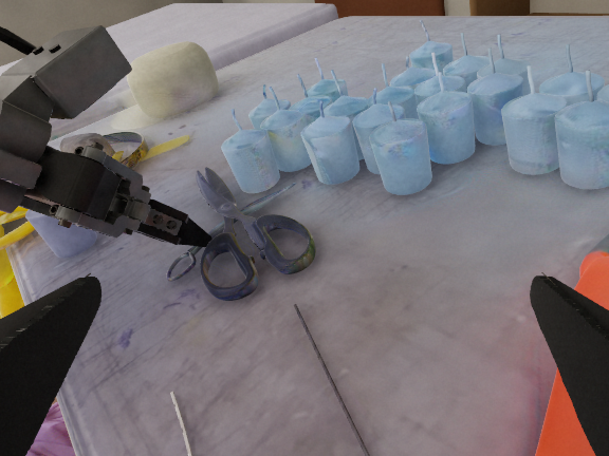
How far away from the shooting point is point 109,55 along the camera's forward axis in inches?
10.58

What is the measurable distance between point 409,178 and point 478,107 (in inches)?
2.98

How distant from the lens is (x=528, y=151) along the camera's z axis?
1.028 feet

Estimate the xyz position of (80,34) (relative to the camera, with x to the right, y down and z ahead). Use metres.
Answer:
(-0.111, -0.097, 0.266)

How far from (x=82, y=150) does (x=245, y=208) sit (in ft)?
0.479

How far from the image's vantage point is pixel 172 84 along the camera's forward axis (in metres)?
0.638

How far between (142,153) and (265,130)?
0.668 ft

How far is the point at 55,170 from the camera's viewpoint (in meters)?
0.244

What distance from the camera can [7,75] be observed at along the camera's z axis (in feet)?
0.880

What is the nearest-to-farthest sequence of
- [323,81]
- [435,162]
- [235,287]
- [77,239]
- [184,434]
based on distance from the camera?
1. [184,434]
2. [235,287]
3. [435,162]
4. [77,239]
5. [323,81]

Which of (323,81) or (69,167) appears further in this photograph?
(323,81)

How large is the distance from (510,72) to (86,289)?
34.0 cm

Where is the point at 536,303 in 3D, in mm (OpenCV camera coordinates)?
(51, 17, 112)

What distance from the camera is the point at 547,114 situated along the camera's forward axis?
0.980ft

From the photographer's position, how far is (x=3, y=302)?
523 mm

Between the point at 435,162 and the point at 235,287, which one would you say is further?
the point at 435,162

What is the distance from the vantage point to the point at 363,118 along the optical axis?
36.7 cm
